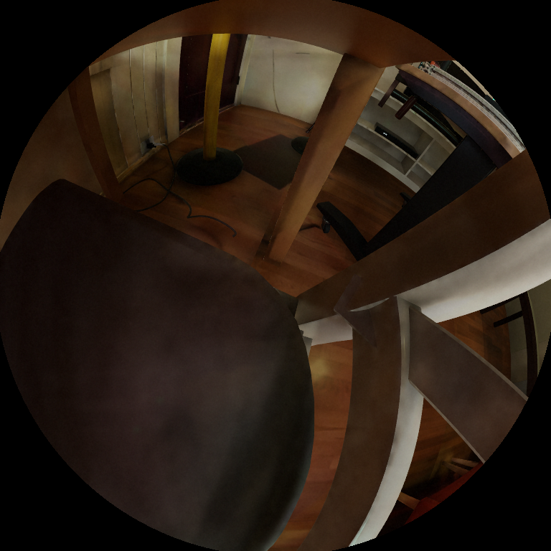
Query: Give the range difference of pixel <188, 83> relative to the white chair at <400, 312>. [inches]
Result: 24.7
Query: Pixel <237, 316> and the disc player at <412, 150>: which is further from the camera?
Result: disc player at <412, 150>
Query: How much farther from the camera is pixel <294, 164> than pixel <300, 171>? [inches]
Result: 25.9
Query: What's the z-distance of pixel <275, 422> from the camera? [inches]
Result: 3.2
Query: If you stretched a string from the disc player at <412, 150> straight to pixel <237, 316>, how long would it be? [inches]
Result: 61.2
Query: What's the distance from my viewpoint to pixel <72, 280>? [inches]
Result: 3.0
